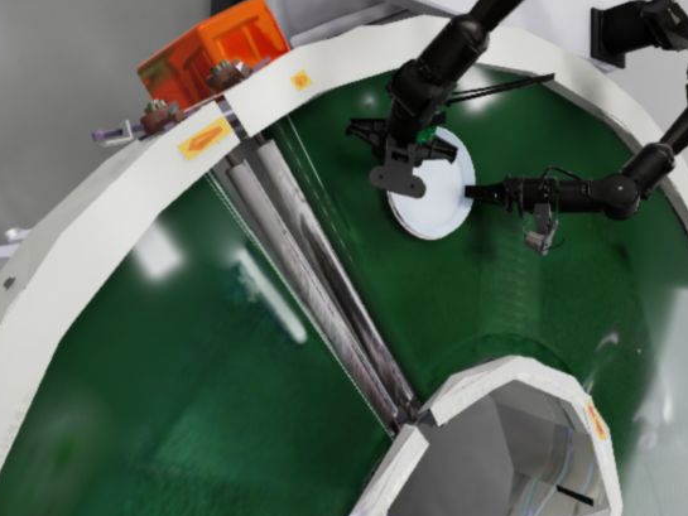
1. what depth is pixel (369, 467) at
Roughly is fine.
109 cm
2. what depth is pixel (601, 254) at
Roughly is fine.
144 cm
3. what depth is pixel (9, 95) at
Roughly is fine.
153 cm
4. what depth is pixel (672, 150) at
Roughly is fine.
111 cm
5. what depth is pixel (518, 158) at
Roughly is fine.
130 cm
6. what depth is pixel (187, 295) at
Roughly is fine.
92 cm
